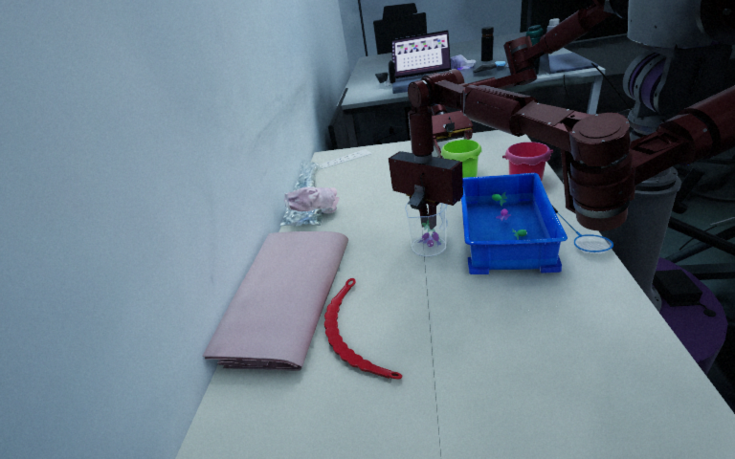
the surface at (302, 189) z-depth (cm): 106.4
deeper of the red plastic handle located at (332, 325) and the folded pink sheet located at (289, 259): folded pink sheet
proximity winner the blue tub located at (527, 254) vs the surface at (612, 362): surface at (612, 362)
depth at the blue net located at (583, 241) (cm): 86.6
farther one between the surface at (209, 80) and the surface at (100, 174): surface at (209, 80)
